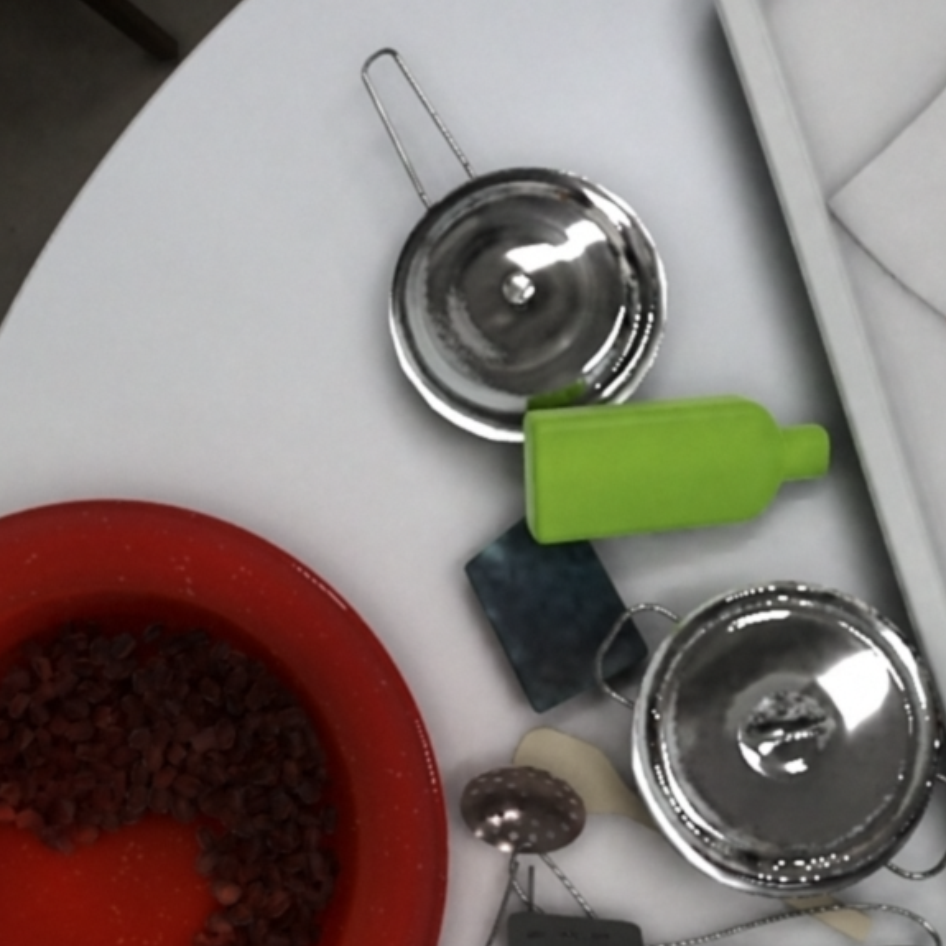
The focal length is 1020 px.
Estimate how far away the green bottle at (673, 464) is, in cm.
37.1
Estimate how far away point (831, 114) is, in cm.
38.4
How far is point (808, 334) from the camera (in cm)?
38.5
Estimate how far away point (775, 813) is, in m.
0.335
